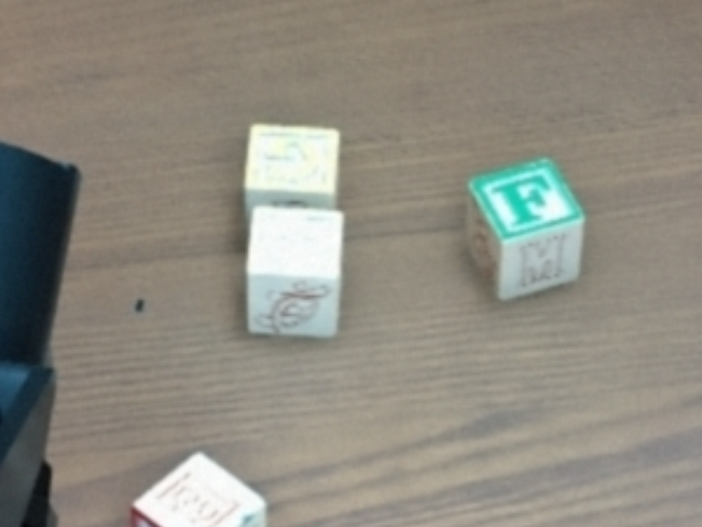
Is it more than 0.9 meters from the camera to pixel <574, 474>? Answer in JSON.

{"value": true}

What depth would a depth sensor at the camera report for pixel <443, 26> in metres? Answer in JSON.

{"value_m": 1.38}

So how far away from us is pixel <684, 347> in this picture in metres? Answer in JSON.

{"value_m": 1.27}

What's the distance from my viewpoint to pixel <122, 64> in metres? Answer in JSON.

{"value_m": 1.36}

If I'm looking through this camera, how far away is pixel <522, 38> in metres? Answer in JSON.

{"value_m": 1.37}

